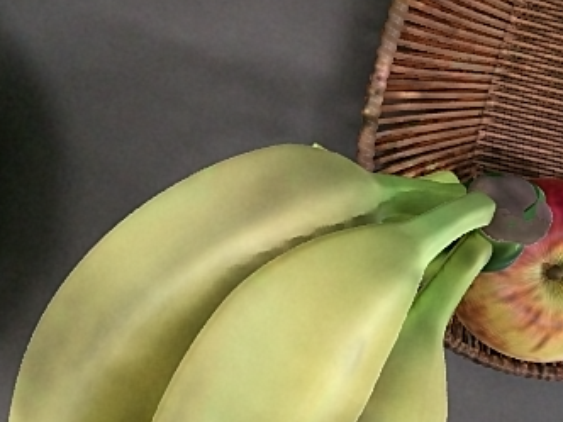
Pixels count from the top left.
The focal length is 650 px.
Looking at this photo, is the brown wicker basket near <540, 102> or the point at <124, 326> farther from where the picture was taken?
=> The brown wicker basket near <540, 102>.
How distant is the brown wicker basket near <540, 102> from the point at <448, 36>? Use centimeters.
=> Around 5.2 cm.
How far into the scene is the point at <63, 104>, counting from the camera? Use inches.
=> Around 11.5 in.
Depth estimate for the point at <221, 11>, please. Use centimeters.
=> Around 29.0 cm.
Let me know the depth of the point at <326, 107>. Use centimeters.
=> Around 30.0 cm.
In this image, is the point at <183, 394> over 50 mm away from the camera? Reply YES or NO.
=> YES.
